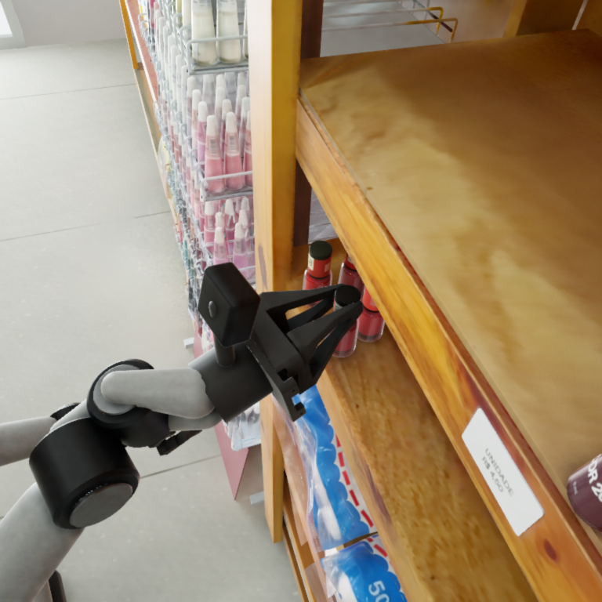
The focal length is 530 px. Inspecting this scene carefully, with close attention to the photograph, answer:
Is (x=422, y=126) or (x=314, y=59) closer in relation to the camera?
(x=422, y=126)

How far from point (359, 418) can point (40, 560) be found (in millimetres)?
270

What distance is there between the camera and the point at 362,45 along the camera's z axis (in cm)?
54.9

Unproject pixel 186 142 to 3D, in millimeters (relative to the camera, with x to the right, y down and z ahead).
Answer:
(-139, -192, 637)

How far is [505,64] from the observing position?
1.476 ft

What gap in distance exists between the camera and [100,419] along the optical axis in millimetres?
392

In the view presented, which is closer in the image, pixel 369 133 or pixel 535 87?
pixel 369 133

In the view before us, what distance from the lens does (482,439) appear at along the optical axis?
0.822ft

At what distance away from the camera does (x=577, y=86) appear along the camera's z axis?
16.92 inches

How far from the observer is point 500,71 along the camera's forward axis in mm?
441

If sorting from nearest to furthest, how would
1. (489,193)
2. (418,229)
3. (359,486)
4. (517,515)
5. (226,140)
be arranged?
(517,515) < (418,229) < (489,193) < (359,486) < (226,140)

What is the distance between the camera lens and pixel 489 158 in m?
0.357

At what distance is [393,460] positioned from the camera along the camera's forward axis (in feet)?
1.435

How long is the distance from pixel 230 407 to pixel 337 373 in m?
0.126

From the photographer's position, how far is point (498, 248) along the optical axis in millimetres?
298

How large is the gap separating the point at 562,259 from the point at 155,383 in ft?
0.930

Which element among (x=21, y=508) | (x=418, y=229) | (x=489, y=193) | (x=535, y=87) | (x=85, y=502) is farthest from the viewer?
(x=535, y=87)

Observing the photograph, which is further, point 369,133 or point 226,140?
point 226,140

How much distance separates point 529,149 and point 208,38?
299 mm

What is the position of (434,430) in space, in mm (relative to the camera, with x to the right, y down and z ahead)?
(116, 113, 456)

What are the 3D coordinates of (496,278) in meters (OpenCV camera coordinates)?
(0.105, -0.012, 0.282)

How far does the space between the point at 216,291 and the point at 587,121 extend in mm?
303

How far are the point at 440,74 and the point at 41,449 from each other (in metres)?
0.425
